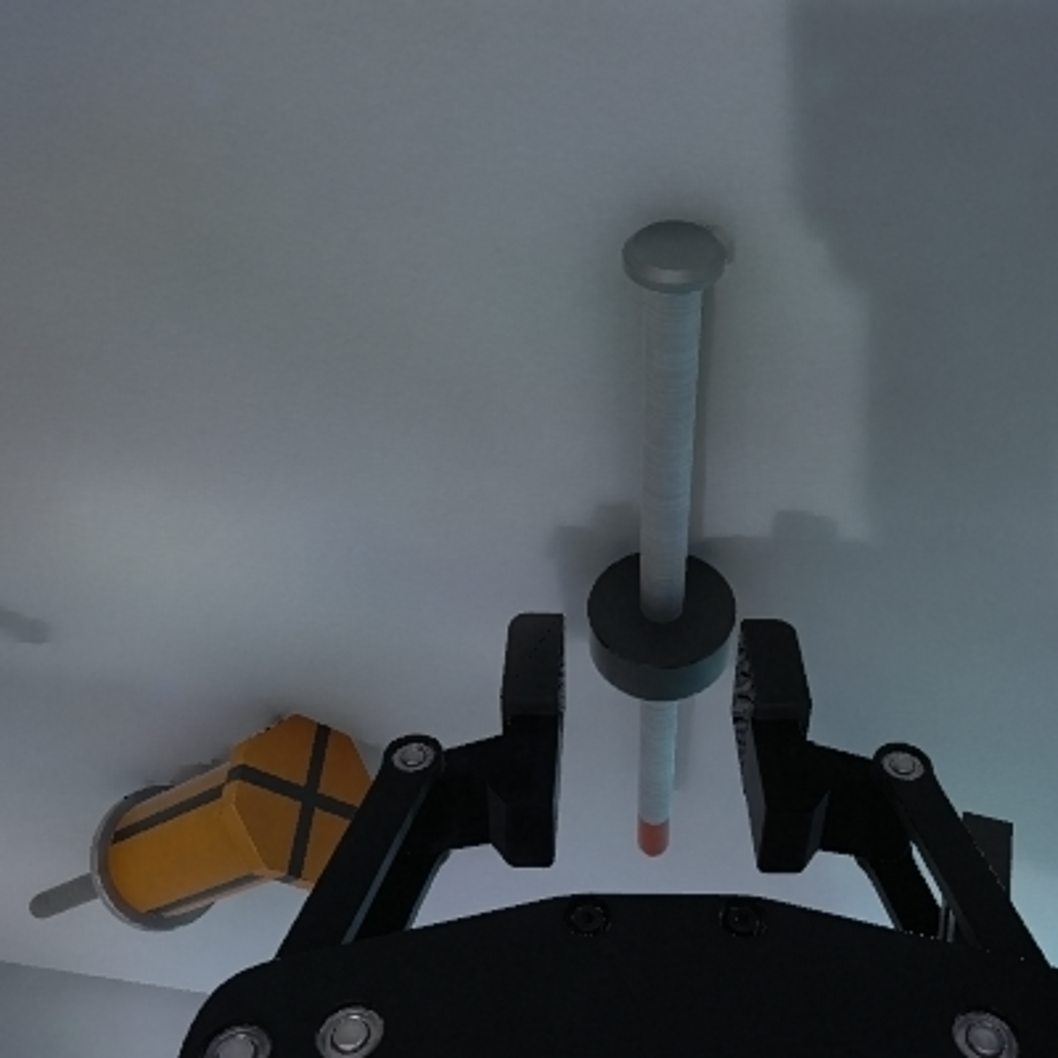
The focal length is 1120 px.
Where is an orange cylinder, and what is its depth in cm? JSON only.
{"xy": [271, 821], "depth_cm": 26.1}
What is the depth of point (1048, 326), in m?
0.170
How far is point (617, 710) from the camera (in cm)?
27.5
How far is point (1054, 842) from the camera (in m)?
0.341
